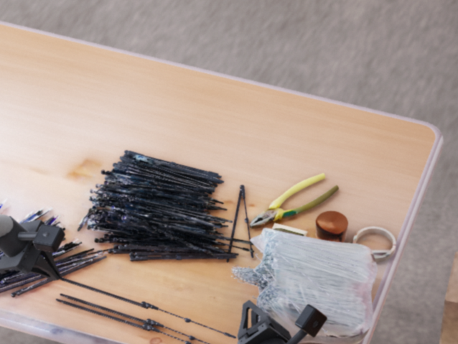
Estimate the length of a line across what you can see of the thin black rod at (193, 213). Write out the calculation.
True size ≈ 18.9 cm
Opposite edges: (129, 199), (230, 222)
Size in pixels = √((230 - 129)² + (222 - 199)²) = 104 px
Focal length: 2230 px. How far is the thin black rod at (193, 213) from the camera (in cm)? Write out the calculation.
Distance from the camera = focal length × true size / size in pixels = 2230 × 18.9 / 104 = 405.3 cm
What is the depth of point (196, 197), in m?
4.107
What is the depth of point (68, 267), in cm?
404.4
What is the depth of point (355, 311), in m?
3.889
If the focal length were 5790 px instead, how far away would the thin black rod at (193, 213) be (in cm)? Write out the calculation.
Distance from the camera = focal length × true size / size in pixels = 5790 × 18.9 / 104 = 1052.2 cm
